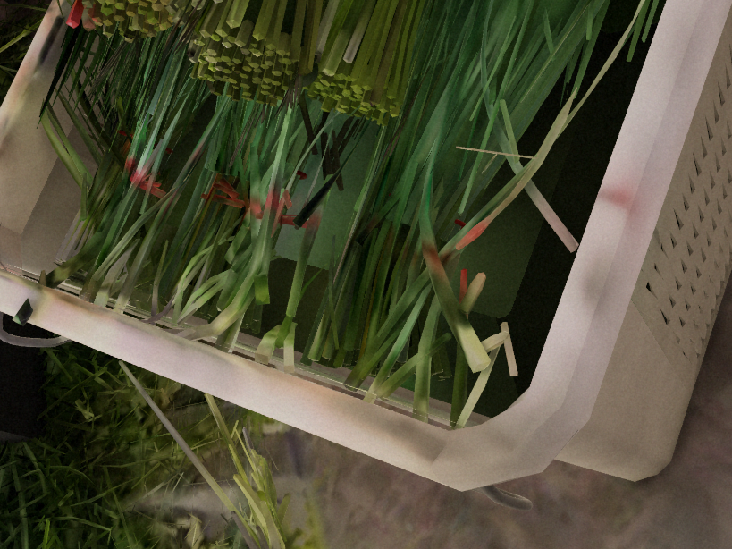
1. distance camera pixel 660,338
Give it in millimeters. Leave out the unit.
611
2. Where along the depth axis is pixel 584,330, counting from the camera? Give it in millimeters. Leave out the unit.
449
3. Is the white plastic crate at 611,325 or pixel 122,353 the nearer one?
white plastic crate at 611,325
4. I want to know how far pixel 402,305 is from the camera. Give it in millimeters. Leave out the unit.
537
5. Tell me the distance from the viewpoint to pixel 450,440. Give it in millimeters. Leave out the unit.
462
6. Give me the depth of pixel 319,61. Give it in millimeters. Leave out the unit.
508
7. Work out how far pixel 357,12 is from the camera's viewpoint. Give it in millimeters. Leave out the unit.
528
